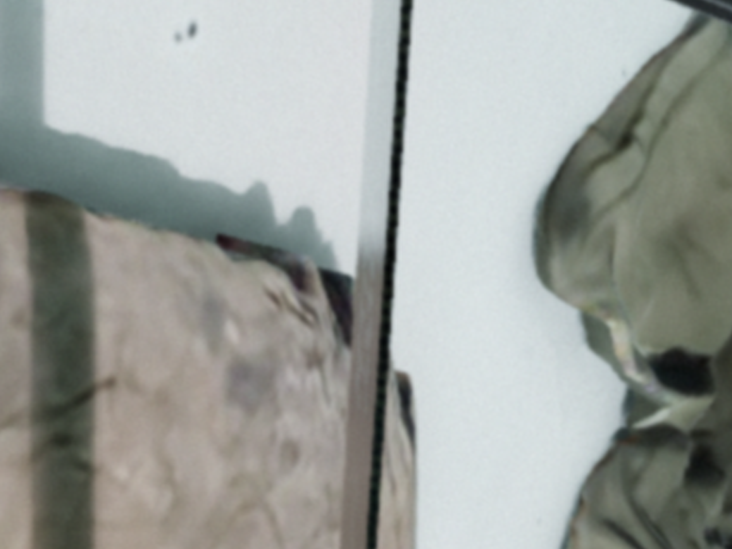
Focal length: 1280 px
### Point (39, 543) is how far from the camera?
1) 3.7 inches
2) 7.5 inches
2) 7.5 inches

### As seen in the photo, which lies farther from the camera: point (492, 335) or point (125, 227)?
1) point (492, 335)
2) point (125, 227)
1) point (492, 335)

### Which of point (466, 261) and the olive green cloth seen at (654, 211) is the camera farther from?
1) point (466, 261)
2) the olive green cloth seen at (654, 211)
2) the olive green cloth seen at (654, 211)

